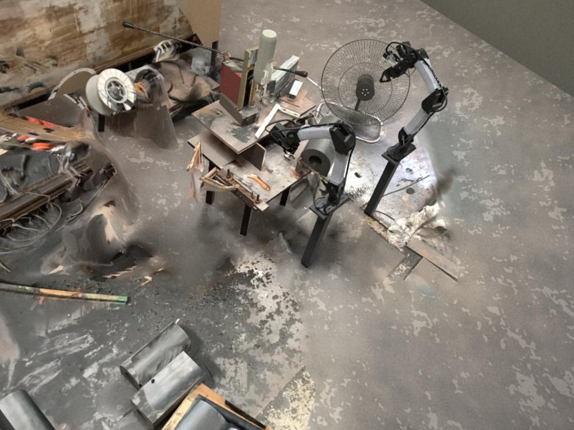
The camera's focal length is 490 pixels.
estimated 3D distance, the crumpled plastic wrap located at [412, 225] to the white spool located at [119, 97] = 2.00 metres
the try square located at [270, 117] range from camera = 2.49 metres
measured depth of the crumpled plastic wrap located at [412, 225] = 3.20 metres
